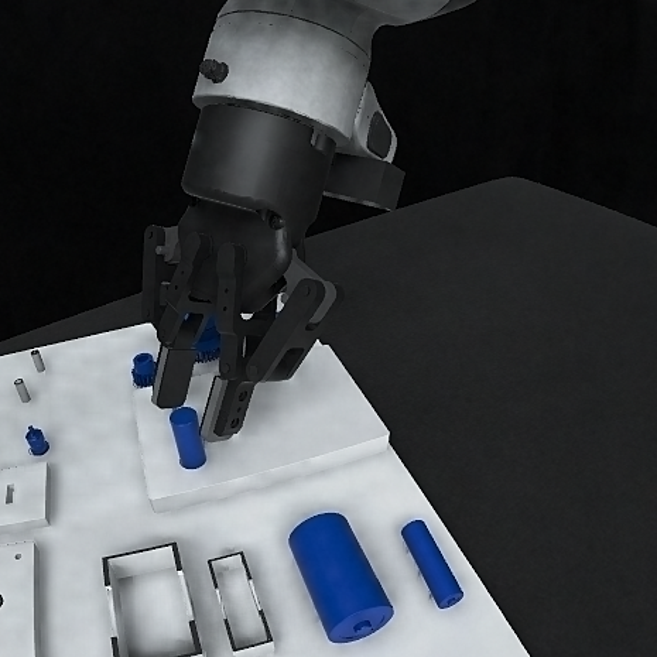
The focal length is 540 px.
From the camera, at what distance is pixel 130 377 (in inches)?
15.81

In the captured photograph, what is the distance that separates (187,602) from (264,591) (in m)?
0.042

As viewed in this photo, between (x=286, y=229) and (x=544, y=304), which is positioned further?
(x=544, y=304)

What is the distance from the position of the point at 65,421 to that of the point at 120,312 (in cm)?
16.4

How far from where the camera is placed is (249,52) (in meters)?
0.229

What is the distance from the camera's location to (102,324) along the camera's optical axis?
48.0 centimetres

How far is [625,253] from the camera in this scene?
1.914 ft

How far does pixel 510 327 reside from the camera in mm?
463

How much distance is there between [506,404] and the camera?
14.93 inches

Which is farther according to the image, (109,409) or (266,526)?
(109,409)

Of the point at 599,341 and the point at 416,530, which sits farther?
the point at 599,341

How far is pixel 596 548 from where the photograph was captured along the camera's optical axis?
10.69 inches

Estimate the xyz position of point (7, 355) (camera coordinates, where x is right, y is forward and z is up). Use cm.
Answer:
(-28.6, 42.6, -2.6)

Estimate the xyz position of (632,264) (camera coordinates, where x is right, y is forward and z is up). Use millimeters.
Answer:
(353, 559, 69)

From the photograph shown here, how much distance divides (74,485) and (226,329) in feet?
0.504

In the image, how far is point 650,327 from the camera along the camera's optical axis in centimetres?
45.5

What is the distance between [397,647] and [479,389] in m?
0.213
